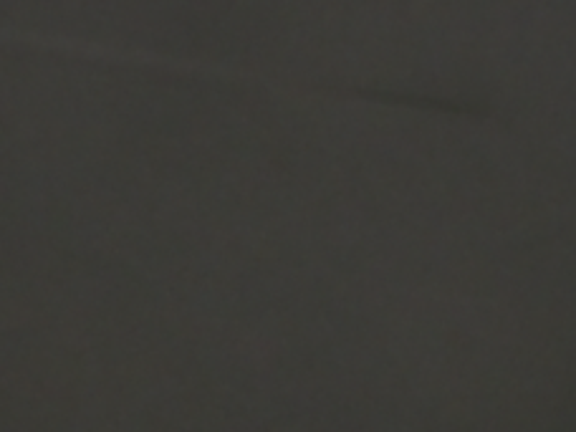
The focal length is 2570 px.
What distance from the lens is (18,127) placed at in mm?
1538

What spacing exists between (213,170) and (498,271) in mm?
177

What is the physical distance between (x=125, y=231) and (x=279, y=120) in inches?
4.91

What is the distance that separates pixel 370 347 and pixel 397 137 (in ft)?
0.448

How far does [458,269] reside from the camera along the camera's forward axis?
59.20 inches

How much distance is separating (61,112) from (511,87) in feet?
0.888

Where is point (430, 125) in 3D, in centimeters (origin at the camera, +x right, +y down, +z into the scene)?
(8.2, -5.2, 147.2)

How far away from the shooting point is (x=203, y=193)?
4.984 ft

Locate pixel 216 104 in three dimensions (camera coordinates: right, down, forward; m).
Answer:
(-0.042, -0.065, 1.495)

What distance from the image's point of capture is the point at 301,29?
1.464 meters

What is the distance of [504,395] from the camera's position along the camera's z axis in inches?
60.21

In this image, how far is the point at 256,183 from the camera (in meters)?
1.509

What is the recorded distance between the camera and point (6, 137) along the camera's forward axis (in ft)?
5.064

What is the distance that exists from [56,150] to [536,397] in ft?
1.054

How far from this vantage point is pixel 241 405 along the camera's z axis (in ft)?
5.152

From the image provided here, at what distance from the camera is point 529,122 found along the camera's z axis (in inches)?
57.42

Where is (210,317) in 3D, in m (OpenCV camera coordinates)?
(-0.046, 0.061, 1.550)
